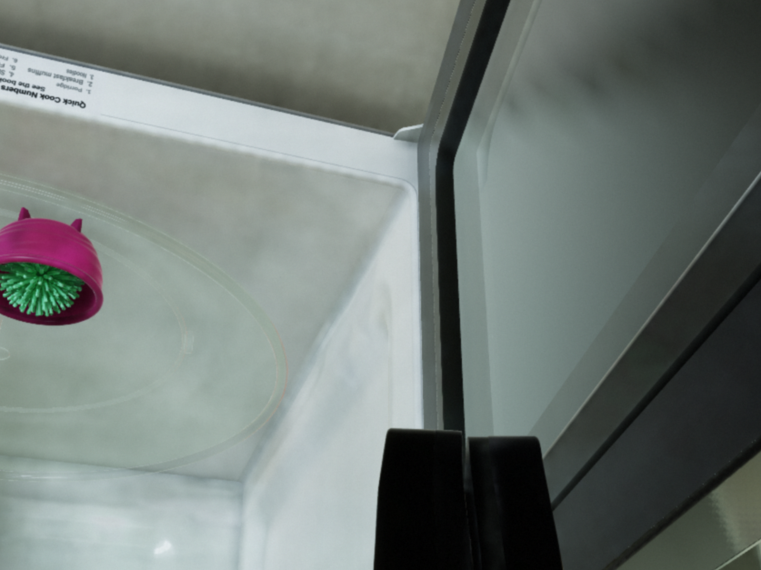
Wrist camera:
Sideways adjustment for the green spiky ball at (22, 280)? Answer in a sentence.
I need to move sideways to line up with the green spiky ball at (22, 280), and the move is 18.9 cm left.
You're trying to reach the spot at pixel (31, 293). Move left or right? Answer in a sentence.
Compared with the jaws, the spot at pixel (31, 293) is off to the left.
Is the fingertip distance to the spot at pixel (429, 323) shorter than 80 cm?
yes
